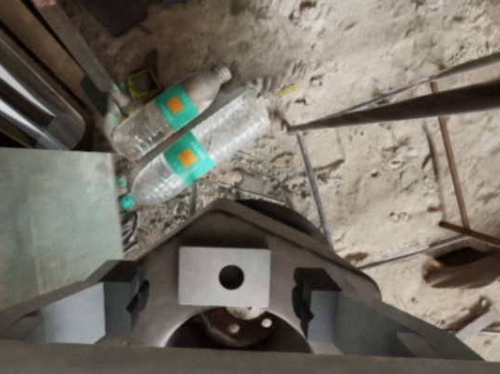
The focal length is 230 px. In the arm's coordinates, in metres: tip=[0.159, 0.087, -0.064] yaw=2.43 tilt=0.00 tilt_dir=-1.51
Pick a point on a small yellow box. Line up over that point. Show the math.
Small yellow box: at (140, 88)
Going straight down, the gripper lands at: (221, 267)
Gap right in the picture ≈ -0.164 m
Gap up in the picture ≈ 0.165 m
Picture right, in the arm's axes = (cos(yaw), sin(yaw)) = (cos(2.43), sin(2.43)) = (-0.757, 0.653)
Picture up, in the arm's axes = (-sin(yaw), cos(yaw)) = (-0.653, -0.757)
Move = gap right * picture right + gap up * picture up = -0.164 * (-0.757, 0.653) + 0.165 * (-0.653, -0.757) = (0.016, -0.232) m
Goal = tip + move = (0.159, 0.087) + (0.016, -0.232) = (0.175, -0.145) m
Length of the move = sqrt(0.016^2 + (-0.232)^2) = 0.233 m
Lined up already (within 0.02 m)? 0.233 >= 0.02, so no
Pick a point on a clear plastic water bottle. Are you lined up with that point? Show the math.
Clear plastic water bottle: at (159, 174)
Going straight down, the gripper lands at: (221, 267)
Gap right in the picture ≈ -0.111 m
Gap up in the picture ≈ 0.011 m
Picture right, in the arm's axes = (cos(yaw), sin(yaw)) = (cos(2.43), sin(2.43)) = (-0.757, 0.653)
Picture up, in the arm's axes = (-sin(yaw), cos(yaw)) = (-0.653, -0.757)
Move = gap right * picture right + gap up * picture up = -0.111 * (-0.757, 0.653) + 0.011 * (-0.653, -0.757) = (0.077, -0.081) m
Goal = tip + move = (0.159, 0.087) + (0.077, -0.081) = (0.236, 0.006) m
Length of the move = sqrt(0.077^2 + (-0.081)^2) = 0.112 m
Lined up (within 0.02 m)? 0.112 >= 0.02, so no
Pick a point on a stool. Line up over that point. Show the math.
Stool: at (443, 107)
Going straight down, the gripper lands at: (221, 267)
Gap right in the picture ≈ 0.122 m
Gap up in the picture ≈ 0.079 m
Picture right, in the arm's axes = (cos(yaw), sin(yaw)) = (cos(2.43), sin(2.43)) = (-0.757, 0.653)
Picture up, in the arm's axes = (-sin(yaw), cos(yaw)) = (-0.653, -0.757)
Move = gap right * picture right + gap up * picture up = 0.122 * (-0.757, 0.653) + 0.079 * (-0.653, -0.757) = (-0.144, 0.020) m
Goal = tip + move = (0.159, 0.087) + (-0.144, 0.020) = (0.015, 0.107) m
Length of the move = sqrt((-0.144)^2 + 0.020^2) = 0.145 m
Lined up already (within 0.02 m)? 0.145 >= 0.02, so no
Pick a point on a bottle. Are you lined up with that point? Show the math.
Bottle: at (159, 111)
Going straight down, the gripper lands at: (221, 267)
Gap right in the picture ≈ -0.115 m
Gap up in the picture ≈ 0.117 m
Picture right, in the arm's axes = (cos(yaw), sin(yaw)) = (cos(2.43), sin(2.43)) = (-0.757, 0.653)
Picture up, in the arm's axes = (-sin(yaw), cos(yaw)) = (-0.653, -0.757)
Move = gap right * picture right + gap up * picture up = -0.115 * (-0.757, 0.653) + 0.117 * (-0.653, -0.757) = (0.011, -0.164) m
Goal = tip + move = (0.159, 0.087) + (0.011, -0.164) = (0.170, -0.077) m
Length of the move = sqrt(0.011^2 + (-0.164)^2) = 0.164 m
Lined up (within 0.02 m)? 0.164 >= 0.02, so no
